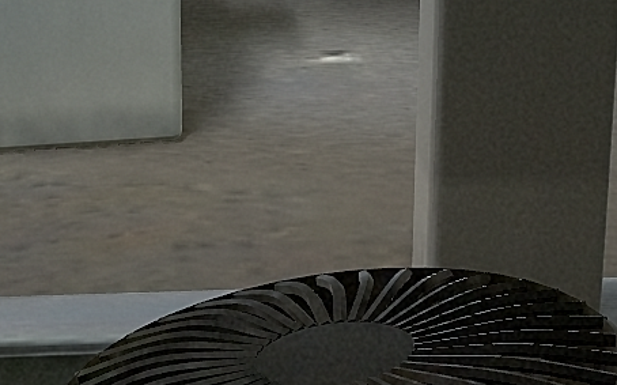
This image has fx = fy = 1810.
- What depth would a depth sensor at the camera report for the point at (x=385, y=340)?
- From the viewpoint of this photo, the point at (x=385, y=340) is 0.631 m away.
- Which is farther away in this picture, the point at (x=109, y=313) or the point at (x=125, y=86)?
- Out of the point at (x=109, y=313) and the point at (x=125, y=86), the one further from the camera is the point at (x=125, y=86).
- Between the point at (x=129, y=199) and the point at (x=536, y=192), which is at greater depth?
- Between the point at (x=129, y=199) and the point at (x=536, y=192), the more distant from the lens is the point at (x=129, y=199).
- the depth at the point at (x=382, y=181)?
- The range from the camera to the point at (x=382, y=181) is 1.117 m.
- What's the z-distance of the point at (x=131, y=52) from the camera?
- The distance from the camera to the point at (x=131, y=52) is 1.169 m.
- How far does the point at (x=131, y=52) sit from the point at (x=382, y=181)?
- distance from the point at (x=382, y=181) to the point at (x=131, y=52) is roughly 0.188 m
